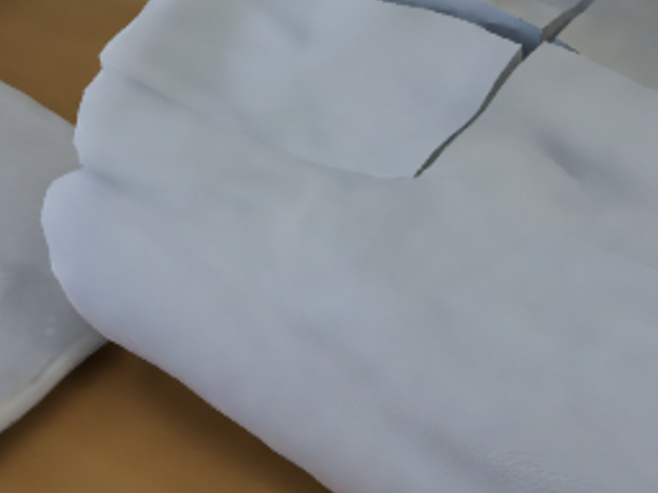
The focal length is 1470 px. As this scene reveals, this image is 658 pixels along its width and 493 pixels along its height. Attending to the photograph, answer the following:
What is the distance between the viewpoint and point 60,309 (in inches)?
16.96

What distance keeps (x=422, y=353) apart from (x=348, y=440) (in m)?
0.042

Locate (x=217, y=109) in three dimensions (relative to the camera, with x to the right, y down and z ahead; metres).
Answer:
(-0.027, -0.034, 0.358)

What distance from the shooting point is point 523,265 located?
1.002ft

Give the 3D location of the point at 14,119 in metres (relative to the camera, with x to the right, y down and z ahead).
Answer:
(-0.109, -0.044, 0.502)

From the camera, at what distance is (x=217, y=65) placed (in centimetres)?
36.3

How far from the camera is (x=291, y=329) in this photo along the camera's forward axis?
0.350 meters

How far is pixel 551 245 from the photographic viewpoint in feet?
1.010

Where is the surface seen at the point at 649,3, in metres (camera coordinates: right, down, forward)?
(0.079, -0.060, 0.364)

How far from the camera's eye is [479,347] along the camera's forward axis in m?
0.313

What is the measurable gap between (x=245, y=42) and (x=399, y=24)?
3.9 centimetres

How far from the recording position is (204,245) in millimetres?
358

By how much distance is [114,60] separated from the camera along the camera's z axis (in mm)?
366

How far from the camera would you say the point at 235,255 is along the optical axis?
0.354 meters
